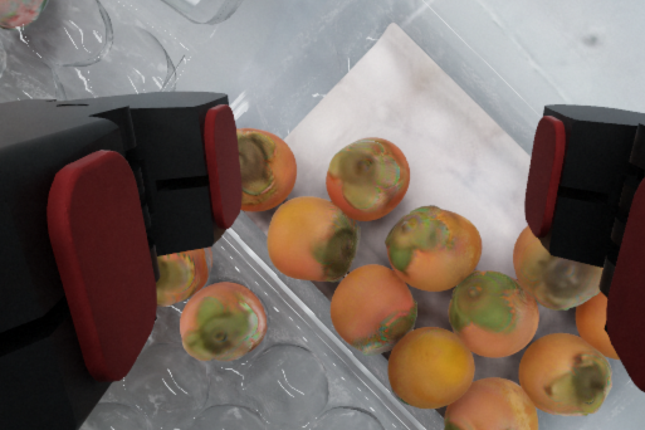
- camera-to-orange persimmon at pixel 497,317 distance: 20.5 centimetres
- the orange persimmon at pixel 497,317 measured width: 4.2 centimetres
- breadth of the reddish-orange persimmon at pixel 362,187: 4.0 centimetres
- the reddish-orange persimmon at pixel 362,187 to the orange persimmon at pixel 497,317 straight line: 8.2 centimetres
- range to the reddish-orange persimmon at pixel 362,187: 21.2 centimetres
